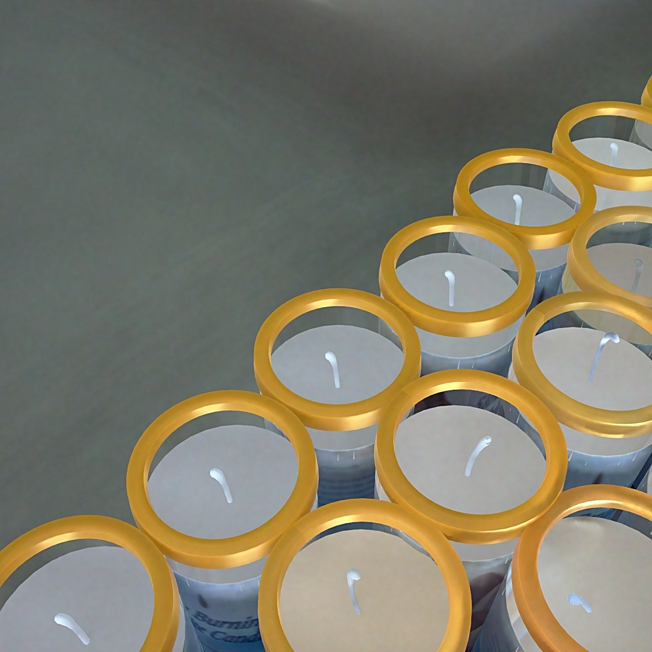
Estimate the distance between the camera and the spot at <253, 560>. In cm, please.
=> 25.5 cm
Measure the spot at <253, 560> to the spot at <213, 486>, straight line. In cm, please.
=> 4.8 cm
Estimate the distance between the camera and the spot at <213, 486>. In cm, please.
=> 29.5 cm
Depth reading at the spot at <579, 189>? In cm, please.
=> 37.5 cm
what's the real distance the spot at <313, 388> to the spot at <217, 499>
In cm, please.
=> 6.5 cm
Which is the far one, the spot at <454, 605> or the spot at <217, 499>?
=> the spot at <217, 499>
